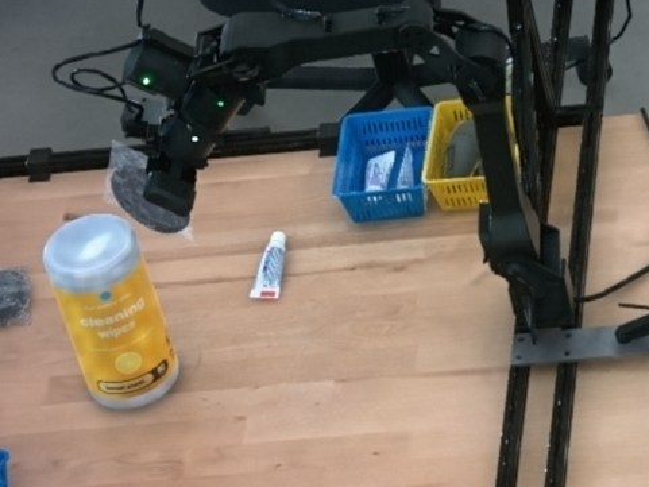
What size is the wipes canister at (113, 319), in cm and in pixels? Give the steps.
Real size ~ 23.1 cm
Endpoints: (79, 218), (142, 405)
Size in pixels = sqrt((142 - 79)**2 + (405 - 218)**2) = 197 px
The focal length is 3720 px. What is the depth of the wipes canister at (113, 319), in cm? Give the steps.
Depth = focal length * real size / size in pixels = 3720 * 23.1 / 197 = 436.2 cm
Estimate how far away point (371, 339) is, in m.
4.310
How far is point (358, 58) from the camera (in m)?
6.120
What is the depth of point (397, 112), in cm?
453.2
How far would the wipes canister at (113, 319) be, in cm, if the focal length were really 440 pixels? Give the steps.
Depth = focal length * real size / size in pixels = 440 * 23.1 / 197 = 51.6 cm
